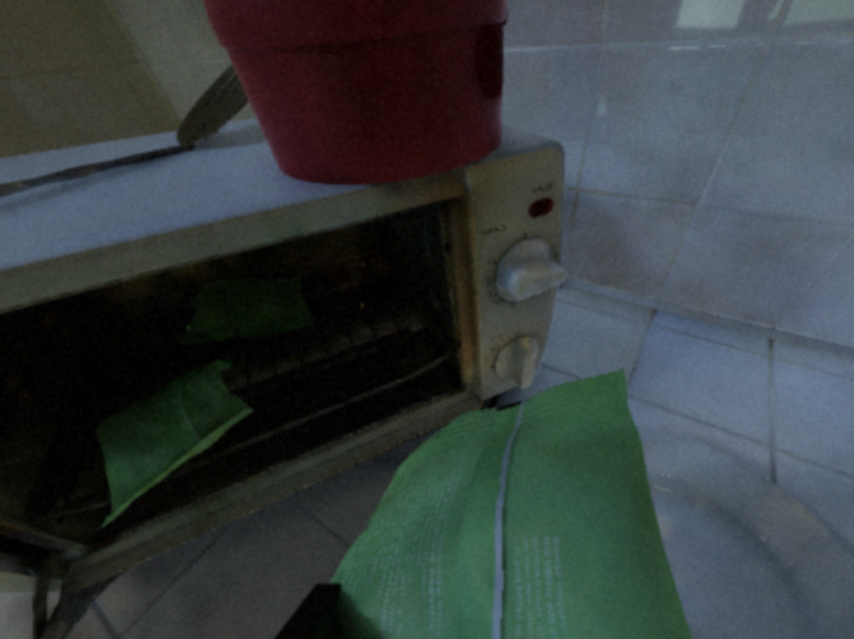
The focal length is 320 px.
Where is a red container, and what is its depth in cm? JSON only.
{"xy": [369, 92], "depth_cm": 11.5}
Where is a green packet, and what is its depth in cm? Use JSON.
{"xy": [179, 416], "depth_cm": 19.5}
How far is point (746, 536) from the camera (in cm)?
20.5
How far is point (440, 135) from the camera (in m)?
0.131
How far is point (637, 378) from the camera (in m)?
0.310
